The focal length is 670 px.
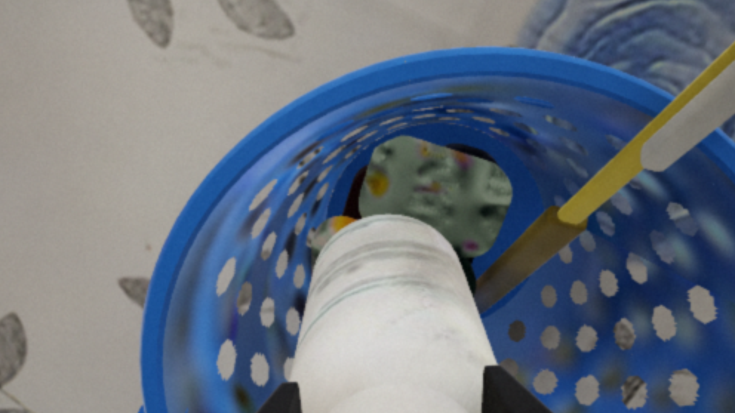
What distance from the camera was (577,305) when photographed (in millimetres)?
214

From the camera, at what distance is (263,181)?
14.6cm

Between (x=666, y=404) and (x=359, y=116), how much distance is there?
0.355 ft

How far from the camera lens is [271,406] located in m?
0.10

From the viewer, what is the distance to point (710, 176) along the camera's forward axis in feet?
0.43

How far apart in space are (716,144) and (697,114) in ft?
0.07

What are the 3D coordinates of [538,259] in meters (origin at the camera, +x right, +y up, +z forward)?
(0.047, -0.015, 0.182)

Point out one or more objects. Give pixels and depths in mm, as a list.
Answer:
- yellow toothbrush [728, 71]: 99 mm

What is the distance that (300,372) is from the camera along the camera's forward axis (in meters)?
0.12

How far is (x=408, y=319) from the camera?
0.12 m

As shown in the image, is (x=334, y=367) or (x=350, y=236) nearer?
(x=334, y=367)

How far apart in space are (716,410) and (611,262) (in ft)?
0.17

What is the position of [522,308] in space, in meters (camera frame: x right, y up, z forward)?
(0.055, -0.036, 0.238)

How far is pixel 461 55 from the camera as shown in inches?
4.67

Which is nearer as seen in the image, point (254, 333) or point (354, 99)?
point (354, 99)

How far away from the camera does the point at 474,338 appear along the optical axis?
12.5 cm

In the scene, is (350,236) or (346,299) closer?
(346,299)
